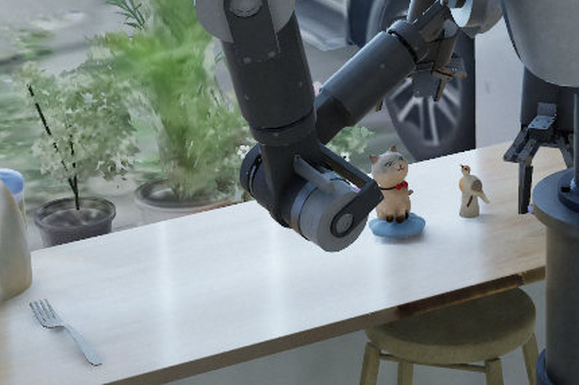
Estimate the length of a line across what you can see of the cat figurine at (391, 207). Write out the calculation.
Physical span ≈ 11.1 cm
Edges: (376, 156), (401, 236)
Span in pixels = √((401 - 376)² + (236 - 156)²) = 84 px
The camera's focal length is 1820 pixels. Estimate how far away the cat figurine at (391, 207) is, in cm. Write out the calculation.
Depth = focal length × physical span / span in pixels = 1820 × 11.1 / 84 = 240.5 cm
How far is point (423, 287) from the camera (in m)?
2.25
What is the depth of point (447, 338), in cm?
238.2
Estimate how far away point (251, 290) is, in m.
2.25
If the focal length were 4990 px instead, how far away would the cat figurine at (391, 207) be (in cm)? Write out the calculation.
Depth = focal length × physical span / span in pixels = 4990 × 11.1 / 84 = 659.4 cm
